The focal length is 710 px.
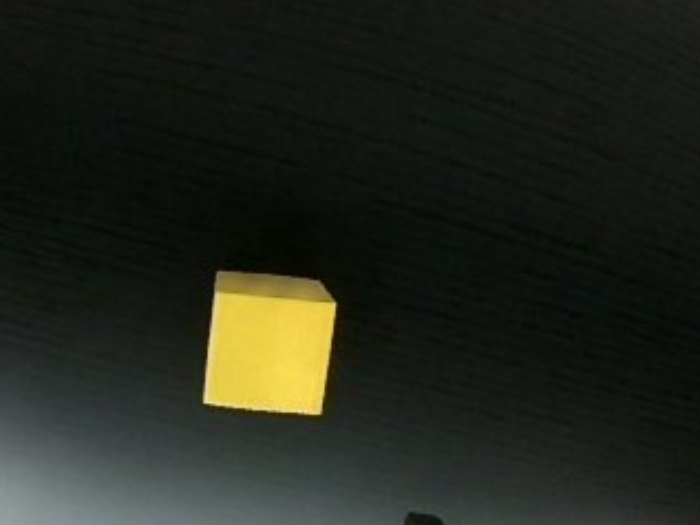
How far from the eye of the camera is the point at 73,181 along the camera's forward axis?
21.6cm

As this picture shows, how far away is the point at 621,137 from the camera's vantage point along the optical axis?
24.1 cm

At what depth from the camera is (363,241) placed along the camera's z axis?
9.15 inches

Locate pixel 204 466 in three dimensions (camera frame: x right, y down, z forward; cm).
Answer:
(-4.9, 7.1, 23.7)

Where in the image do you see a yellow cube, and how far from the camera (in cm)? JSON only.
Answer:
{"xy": [248, 309], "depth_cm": 19.5}

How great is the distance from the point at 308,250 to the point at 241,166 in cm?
3.5

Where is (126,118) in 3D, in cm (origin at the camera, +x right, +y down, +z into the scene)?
(-7.1, -4.6, 21.5)

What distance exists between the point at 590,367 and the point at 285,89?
0.147 meters

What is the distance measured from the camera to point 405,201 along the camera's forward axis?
0.763 feet

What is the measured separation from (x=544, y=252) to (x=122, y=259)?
14.3 cm

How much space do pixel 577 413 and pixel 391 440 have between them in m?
0.071

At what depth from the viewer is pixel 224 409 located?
0.770 ft

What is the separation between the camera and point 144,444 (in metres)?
0.233

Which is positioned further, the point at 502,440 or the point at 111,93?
the point at 502,440

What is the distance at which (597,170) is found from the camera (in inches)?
9.48

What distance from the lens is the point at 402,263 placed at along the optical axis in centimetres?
23.6
